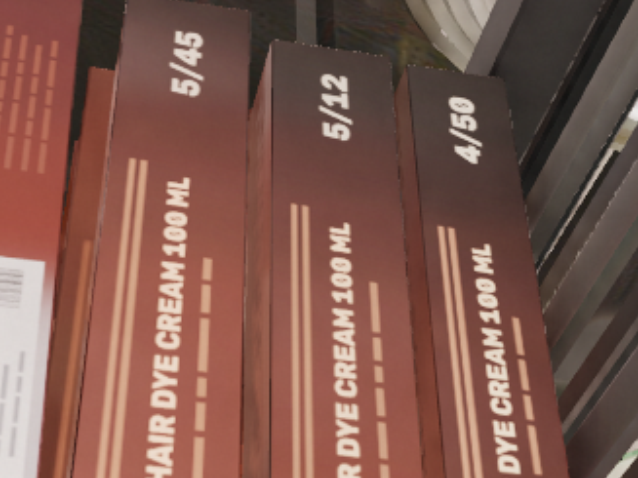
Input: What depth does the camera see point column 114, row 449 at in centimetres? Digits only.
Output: 31.5
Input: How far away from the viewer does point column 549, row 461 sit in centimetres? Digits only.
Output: 34.5
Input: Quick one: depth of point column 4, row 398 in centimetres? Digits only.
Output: 31.9
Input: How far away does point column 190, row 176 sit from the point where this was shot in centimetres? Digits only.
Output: 38.1
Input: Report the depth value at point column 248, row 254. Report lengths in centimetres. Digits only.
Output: 41.0
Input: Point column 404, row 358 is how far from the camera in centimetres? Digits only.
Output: 35.6
